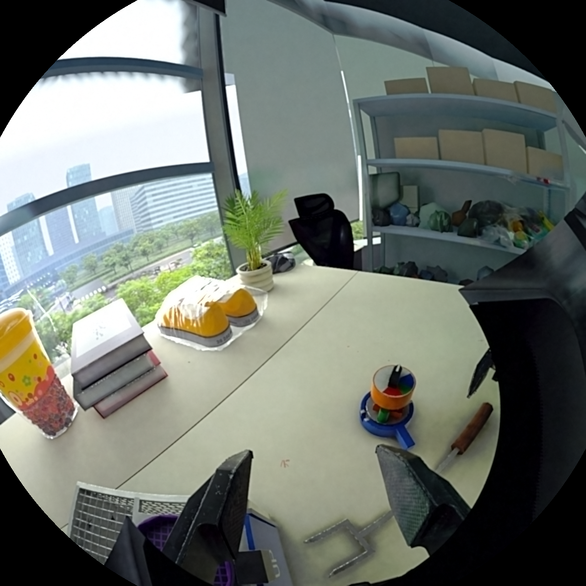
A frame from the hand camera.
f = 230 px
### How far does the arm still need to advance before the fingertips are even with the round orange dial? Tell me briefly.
About 12.8 cm, forward only.

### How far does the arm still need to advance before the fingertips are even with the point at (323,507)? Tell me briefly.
About 7.5 cm, forward only.

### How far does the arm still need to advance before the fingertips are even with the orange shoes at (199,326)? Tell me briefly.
About 33.9 cm, forward only.

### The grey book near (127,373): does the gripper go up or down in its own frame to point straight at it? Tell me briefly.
It's down.

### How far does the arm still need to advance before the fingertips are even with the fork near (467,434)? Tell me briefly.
About 8.9 cm, forward only.

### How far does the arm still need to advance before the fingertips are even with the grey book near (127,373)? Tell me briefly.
About 21.9 cm, forward only.

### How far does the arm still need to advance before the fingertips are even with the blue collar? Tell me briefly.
About 12.7 cm, forward only.

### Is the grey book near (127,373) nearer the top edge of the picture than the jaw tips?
Yes.

